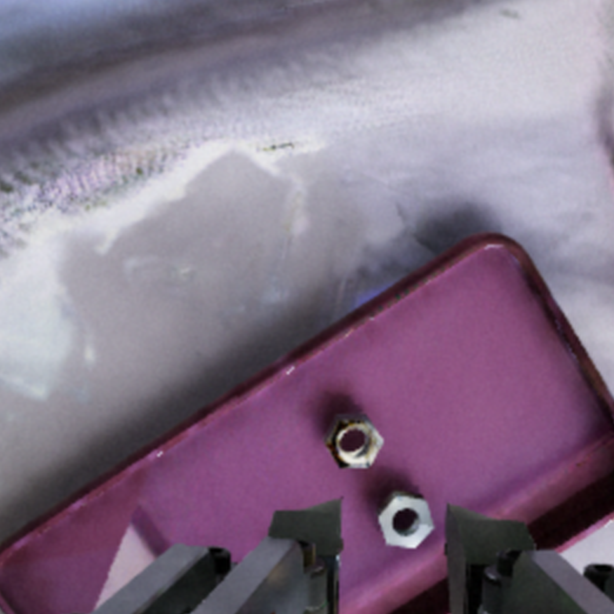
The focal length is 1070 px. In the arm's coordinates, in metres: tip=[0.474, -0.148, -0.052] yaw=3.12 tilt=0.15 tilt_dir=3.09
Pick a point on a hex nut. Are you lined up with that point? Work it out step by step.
Hex nut: at (408, 499)
Where the gripper would land: (365, 462)
Offset right in the picture ≈ 0.011 m
Offset up in the picture ≈ -0.010 m
Picture right, in the arm's axes = (cos(yaw), sin(yaw)) = (cos(3.12), sin(3.12)) = (-1.000, 0.022)
Picture up, in the arm's axes = (-sin(yaw), cos(yaw)) = (-0.022, -1.000)
Move = offset right × picture right + offset up × picture up = 0.011 × (-1.000, 0.022) + (-0.010) × (-0.022, -1.000) = (-0.011, 0.010) m
New position = tip + move = (0.474, -0.148) + (-0.011, 0.010) = (0.463, -0.138) m
Distance to move = √((-0.011)² + 0.010²) = 0.015 m
Lined up (within 0.02 m)? 0.015 < 0.02, so yes
